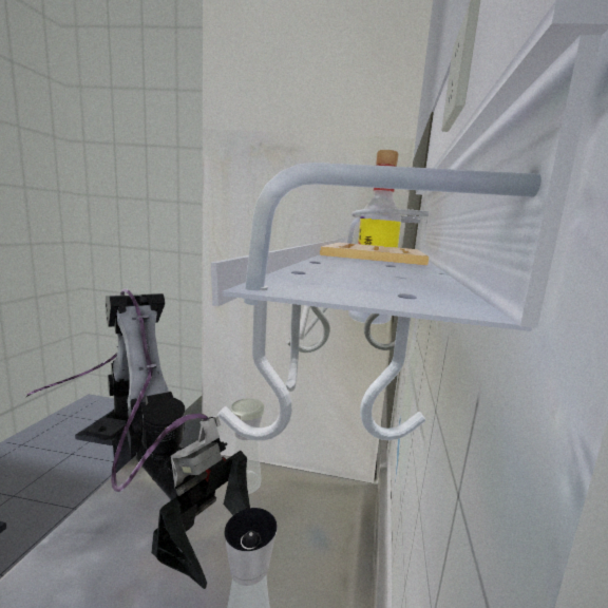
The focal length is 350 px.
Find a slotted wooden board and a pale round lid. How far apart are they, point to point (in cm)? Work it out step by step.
Slotted wooden board: pixel (360, 252), depth ~ 34.6 cm
Pale round lid: pixel (255, 410), depth ~ 67.1 cm
Offset across the image ~ 30.9 cm
Depth offset = 67.1 - 34.6 = 32.5 cm
Straight-line distance = sqrt(offset across the image**2 + depth offset**2) = sqrt(30.9**2 + 32.5**2) = 44.8 cm
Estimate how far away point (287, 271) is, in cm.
21.9
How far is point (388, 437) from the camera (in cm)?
18.0
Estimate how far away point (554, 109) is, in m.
0.120
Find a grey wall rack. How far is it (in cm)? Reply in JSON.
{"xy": [485, 257], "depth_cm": 18.3}
